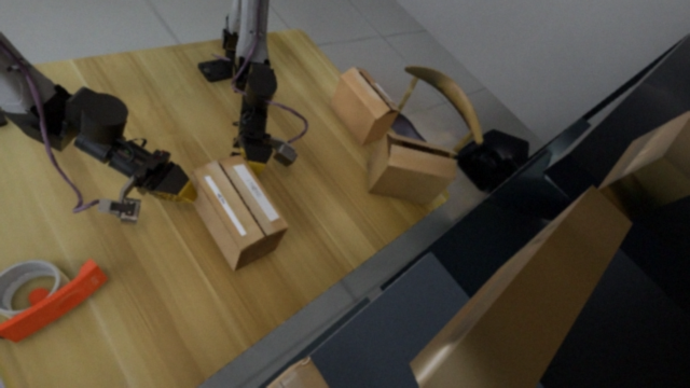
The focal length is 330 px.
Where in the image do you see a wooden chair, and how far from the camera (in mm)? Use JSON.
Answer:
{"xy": [405, 129], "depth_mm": 1558}

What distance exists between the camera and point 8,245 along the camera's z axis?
55.9 cm

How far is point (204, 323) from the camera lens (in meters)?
0.597

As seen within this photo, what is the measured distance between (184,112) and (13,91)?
37.7 centimetres

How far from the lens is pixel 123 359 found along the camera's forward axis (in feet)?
1.745

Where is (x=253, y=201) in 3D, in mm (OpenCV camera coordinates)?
(-165, 13, 595)

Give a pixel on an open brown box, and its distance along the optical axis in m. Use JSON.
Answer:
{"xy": [405, 178], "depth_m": 0.835}

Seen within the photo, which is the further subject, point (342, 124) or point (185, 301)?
point (342, 124)

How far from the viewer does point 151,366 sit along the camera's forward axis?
0.539m

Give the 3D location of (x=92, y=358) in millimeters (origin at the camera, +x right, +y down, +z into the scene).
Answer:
(-400, 260, 519)

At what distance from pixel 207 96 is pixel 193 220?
1.212 ft

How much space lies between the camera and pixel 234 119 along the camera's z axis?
0.866 meters

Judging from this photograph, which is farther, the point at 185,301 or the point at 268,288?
the point at 268,288

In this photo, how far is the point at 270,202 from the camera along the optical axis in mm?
611

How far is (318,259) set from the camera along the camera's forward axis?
2.426 feet

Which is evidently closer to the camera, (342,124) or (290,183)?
(290,183)

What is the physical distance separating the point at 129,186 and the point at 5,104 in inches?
7.44

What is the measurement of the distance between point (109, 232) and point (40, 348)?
204 mm

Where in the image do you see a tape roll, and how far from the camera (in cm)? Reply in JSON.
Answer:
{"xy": [25, 272], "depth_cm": 53.0}

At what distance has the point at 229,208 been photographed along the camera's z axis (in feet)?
1.872
